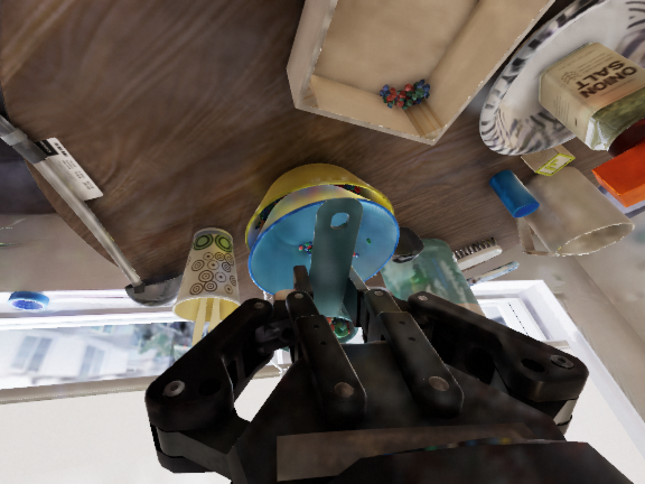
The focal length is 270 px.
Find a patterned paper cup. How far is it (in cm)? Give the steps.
Location: (213, 258)
Edges: (184, 269), (238, 285)
Size in the image = sqrt((238 - 184)**2 + (285 - 269)**2) = 56 px
Actual size ~ 7.3 cm
Depth = focal length * actual size / size in the image = 270 * 7.3 / 56 = 35.2 cm
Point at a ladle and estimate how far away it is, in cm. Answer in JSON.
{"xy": [46, 158], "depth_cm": 26.9}
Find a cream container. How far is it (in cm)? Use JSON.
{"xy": [573, 201], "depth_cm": 33.8}
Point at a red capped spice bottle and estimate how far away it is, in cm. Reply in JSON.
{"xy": [592, 111], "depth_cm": 21.8}
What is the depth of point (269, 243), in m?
0.353
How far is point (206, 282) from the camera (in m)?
0.334
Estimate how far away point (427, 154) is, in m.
0.329
